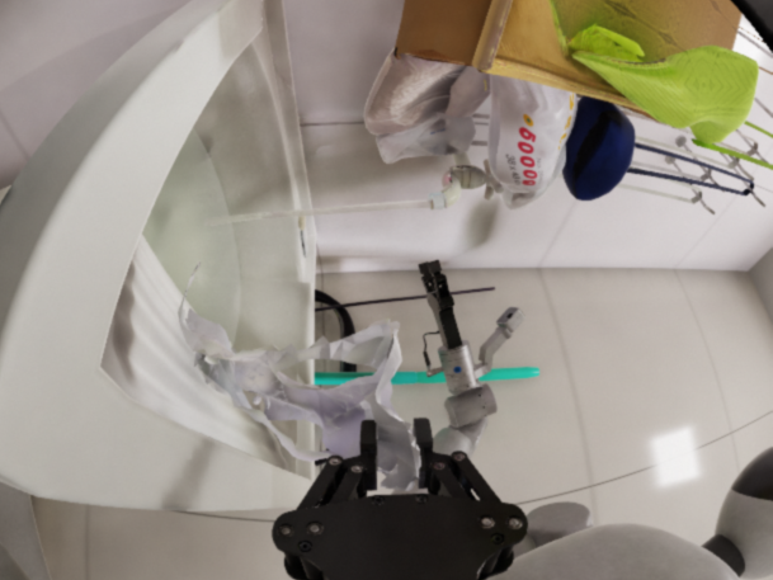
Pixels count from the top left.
lateral move to align with the plastic bag @ (443, 138) ... right 8 cm
fingers-to-plastic bag @ (443, 138) vertical offset, gripper frame ... up 18 cm
fingertips to the plastic bag @ (443, 138) along approach axis ... 37 cm
lateral gap from the fingertips to the green cloth @ (706, 104) ... right 23 cm
the green cloth @ (706, 104) vertical displacement from fingertip boresight, wrist camera ... up 20 cm
fingertip line-up move for the navy blue bag @ (598, 149) ... right 27 cm, up 18 cm
